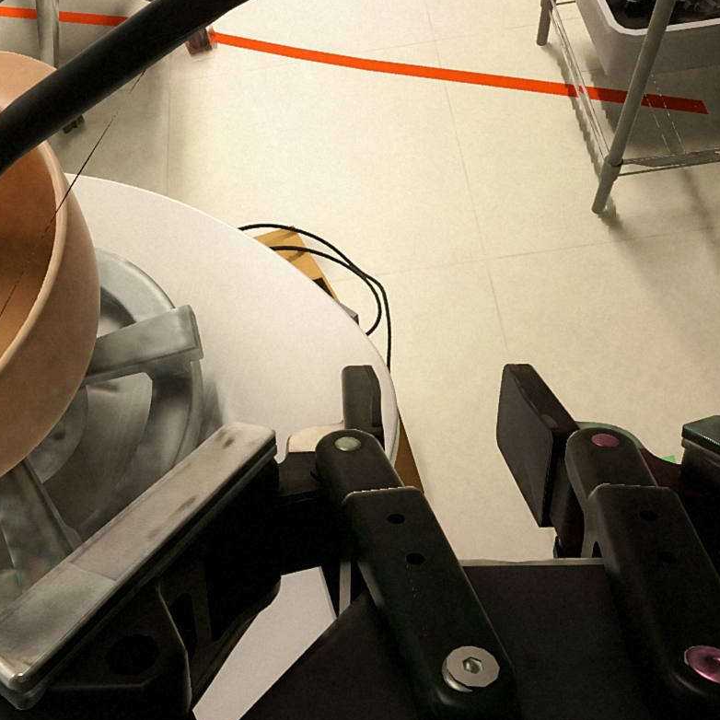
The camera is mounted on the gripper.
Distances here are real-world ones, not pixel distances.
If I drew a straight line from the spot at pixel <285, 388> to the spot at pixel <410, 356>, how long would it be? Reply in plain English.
I get 1013 millimeters.
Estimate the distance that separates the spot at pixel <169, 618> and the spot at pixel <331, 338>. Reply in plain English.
Around 154 millimeters.
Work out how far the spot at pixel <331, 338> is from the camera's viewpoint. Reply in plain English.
234 millimeters.
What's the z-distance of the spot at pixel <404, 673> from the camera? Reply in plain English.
Estimated at 81 millimeters.
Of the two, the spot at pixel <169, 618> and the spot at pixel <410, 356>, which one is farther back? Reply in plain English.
The spot at pixel <410, 356> is further.
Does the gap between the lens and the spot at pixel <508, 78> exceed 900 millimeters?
yes
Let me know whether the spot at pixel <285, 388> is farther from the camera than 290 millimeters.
no
